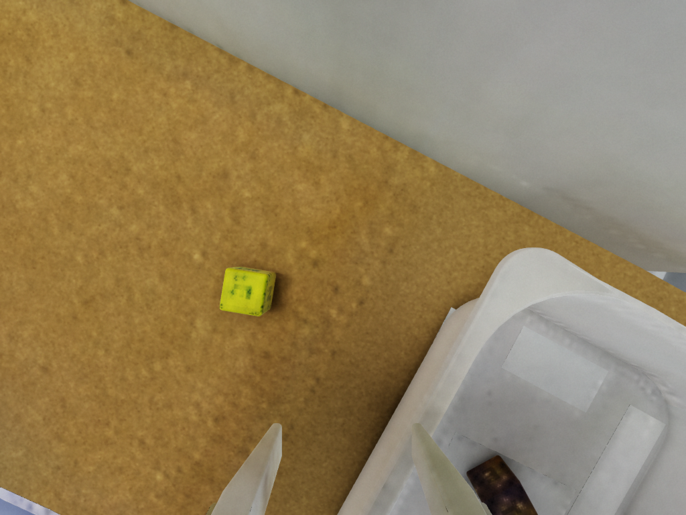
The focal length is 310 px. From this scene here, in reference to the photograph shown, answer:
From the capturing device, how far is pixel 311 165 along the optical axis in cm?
29.6

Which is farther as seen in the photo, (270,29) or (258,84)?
(258,84)

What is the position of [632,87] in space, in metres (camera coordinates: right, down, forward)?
(0.124, -0.073, 0.133)

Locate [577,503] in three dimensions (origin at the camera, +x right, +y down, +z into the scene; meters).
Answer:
(0.222, 0.232, 0.294)

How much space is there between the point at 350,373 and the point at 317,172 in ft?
0.638

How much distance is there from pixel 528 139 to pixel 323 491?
0.344 metres

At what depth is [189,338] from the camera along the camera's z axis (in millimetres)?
298

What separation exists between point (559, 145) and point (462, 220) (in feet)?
0.367

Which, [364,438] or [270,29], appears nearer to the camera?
[270,29]

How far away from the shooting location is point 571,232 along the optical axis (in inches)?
11.63

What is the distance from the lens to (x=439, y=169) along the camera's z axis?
29.6cm

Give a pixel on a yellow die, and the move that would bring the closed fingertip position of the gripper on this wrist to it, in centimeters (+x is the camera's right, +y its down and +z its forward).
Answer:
[258, 286], offset (-7.3, -6.9, 10.0)

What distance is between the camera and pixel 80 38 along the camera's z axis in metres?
0.297

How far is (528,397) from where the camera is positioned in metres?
0.294

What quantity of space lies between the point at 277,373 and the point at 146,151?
24.6 centimetres

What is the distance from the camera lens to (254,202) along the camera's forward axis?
0.297m

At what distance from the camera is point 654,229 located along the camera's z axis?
0.736 ft
